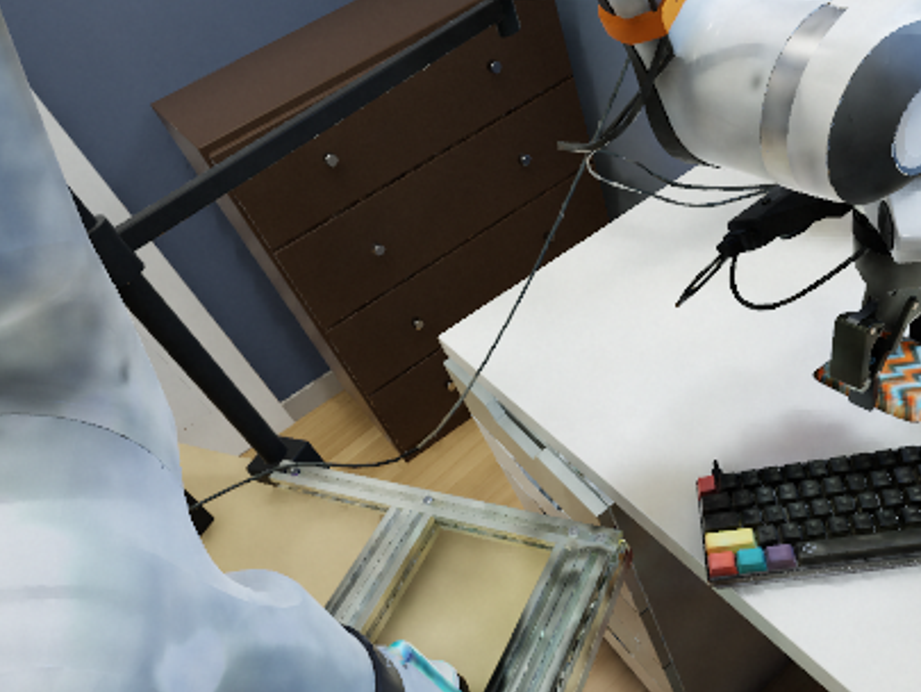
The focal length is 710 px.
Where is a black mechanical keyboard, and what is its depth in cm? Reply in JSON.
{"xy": [817, 529], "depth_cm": 58.8}
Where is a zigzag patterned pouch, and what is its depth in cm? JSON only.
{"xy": [910, 388], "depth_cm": 58.0}
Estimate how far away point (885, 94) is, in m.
0.340
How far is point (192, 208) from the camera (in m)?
0.649
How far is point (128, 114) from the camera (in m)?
1.572
